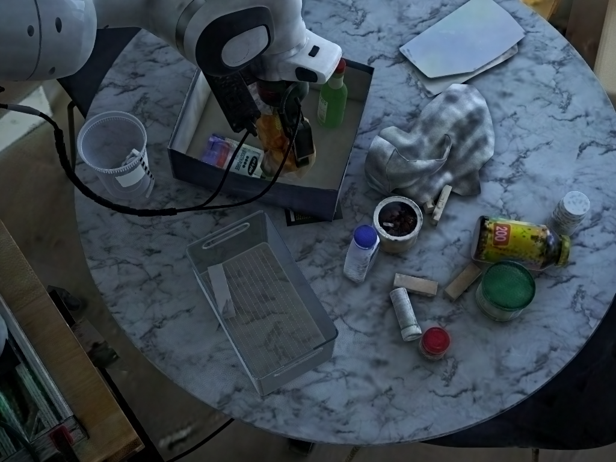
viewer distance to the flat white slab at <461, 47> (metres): 1.64
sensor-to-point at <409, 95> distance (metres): 1.60
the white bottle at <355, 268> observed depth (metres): 1.37
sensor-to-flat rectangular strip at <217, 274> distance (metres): 1.42
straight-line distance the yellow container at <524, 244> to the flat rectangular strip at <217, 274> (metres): 0.53
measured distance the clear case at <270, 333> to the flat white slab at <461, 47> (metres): 0.70
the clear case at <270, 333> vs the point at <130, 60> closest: clear case at <270, 333>
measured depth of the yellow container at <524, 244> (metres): 1.39
